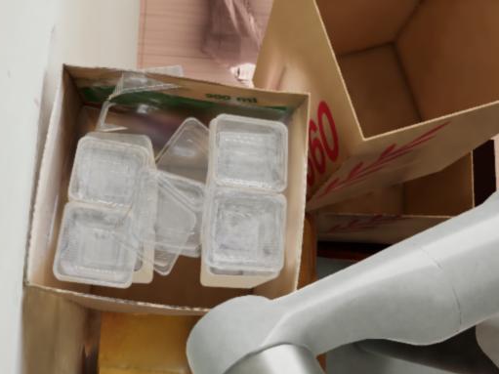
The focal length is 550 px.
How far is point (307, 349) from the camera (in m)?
0.41
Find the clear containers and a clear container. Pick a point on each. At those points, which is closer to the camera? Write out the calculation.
Clear containers: at (237, 216), depth ≈ 73.2 cm
Clear container: at (156, 227), depth ≈ 65.3 cm
Compare the depths: 65.3 < 73.2
Closer: clear container
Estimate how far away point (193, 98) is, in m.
0.74
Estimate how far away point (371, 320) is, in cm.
42.6
